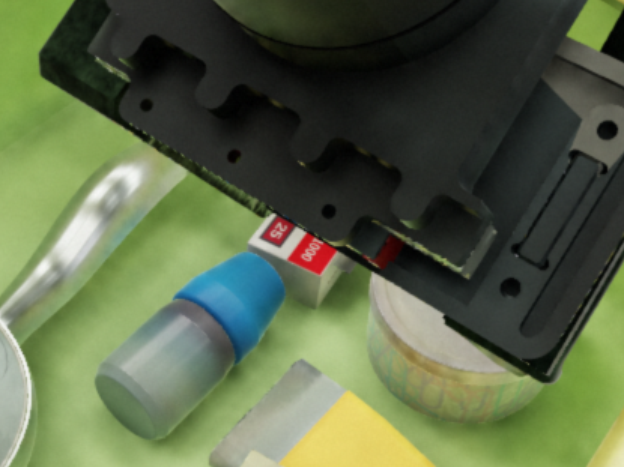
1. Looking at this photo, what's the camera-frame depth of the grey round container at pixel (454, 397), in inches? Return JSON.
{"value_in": 13.9}
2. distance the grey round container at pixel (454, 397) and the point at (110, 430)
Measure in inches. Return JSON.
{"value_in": 3.9}
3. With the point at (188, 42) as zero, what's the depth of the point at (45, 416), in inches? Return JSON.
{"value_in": 5.9}
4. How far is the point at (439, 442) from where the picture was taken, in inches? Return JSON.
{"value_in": 14.3}
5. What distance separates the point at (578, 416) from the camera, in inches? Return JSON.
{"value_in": 14.7}
